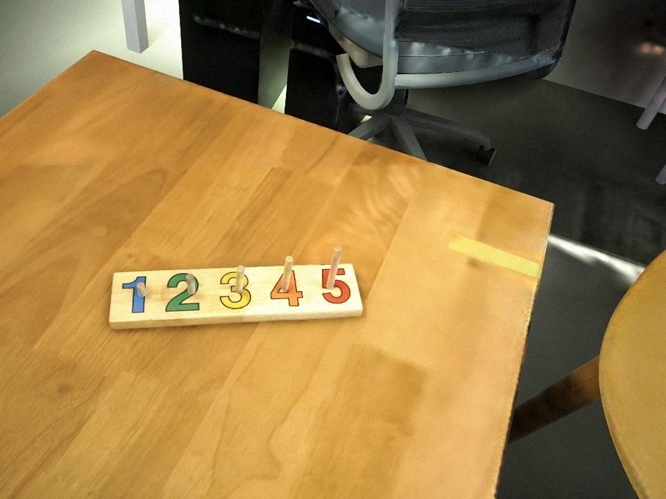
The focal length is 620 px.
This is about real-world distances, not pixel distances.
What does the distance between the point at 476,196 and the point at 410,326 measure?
20.4 centimetres

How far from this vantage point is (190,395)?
48.7 centimetres

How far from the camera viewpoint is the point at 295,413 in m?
0.488

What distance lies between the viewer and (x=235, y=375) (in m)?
0.504

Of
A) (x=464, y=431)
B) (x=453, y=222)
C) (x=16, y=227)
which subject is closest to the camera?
(x=464, y=431)

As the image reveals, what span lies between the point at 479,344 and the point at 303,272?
17.0 cm

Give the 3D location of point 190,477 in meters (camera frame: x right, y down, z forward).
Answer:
(-0.102, 0.163, 0.444)

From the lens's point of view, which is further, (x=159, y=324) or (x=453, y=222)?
(x=453, y=222)

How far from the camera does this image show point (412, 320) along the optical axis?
56.5cm

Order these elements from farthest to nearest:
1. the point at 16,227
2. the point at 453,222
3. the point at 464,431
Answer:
1. the point at 453,222
2. the point at 16,227
3. the point at 464,431

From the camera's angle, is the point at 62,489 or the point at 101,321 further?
the point at 101,321

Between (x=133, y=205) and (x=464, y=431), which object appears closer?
(x=464, y=431)

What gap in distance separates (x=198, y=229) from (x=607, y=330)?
38.5 cm

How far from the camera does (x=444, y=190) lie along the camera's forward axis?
69.2 centimetres

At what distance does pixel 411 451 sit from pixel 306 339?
12.7 centimetres

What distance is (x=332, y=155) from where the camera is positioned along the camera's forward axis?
70.8cm

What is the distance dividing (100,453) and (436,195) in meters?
0.423

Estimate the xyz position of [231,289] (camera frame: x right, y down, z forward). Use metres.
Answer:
(-0.089, 0.035, 0.547)

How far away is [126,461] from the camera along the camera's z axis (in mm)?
446

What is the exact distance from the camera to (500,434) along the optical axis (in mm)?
499

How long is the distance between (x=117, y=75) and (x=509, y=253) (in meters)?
0.509

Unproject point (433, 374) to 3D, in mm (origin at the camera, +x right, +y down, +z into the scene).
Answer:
(85, 106, 529)

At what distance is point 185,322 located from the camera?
52.5 centimetres
